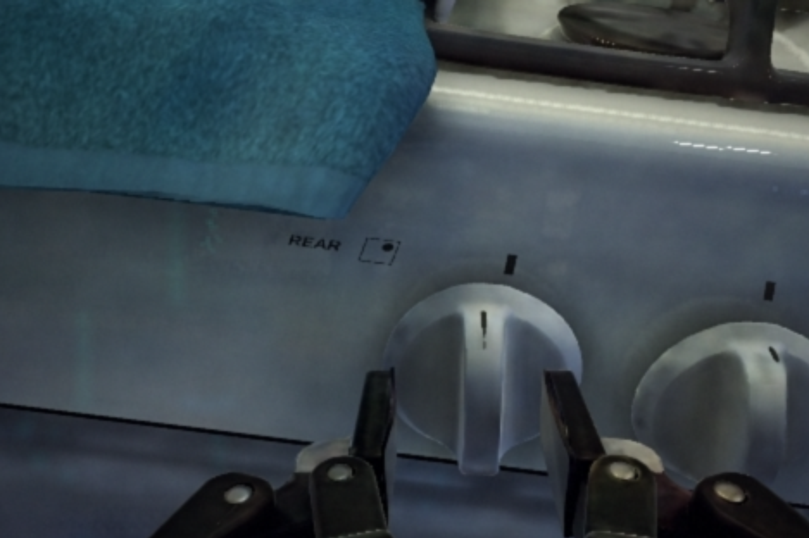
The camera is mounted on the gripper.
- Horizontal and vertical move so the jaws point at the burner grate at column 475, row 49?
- right: 0.4 centimetres, then up: 7.9 centimetres
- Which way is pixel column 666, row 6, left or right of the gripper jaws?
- right
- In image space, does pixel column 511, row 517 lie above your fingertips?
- no
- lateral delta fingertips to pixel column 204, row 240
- left: 7.6 centimetres
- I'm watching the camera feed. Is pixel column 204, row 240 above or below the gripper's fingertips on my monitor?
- above
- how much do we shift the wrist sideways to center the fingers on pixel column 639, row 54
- right: 5.7 centimetres
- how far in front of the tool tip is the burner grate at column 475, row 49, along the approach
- 7.9 centimetres
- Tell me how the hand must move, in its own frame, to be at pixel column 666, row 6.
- right: 13.2 centimetres, then up: 9.0 centimetres, then forward: 30.4 centimetres
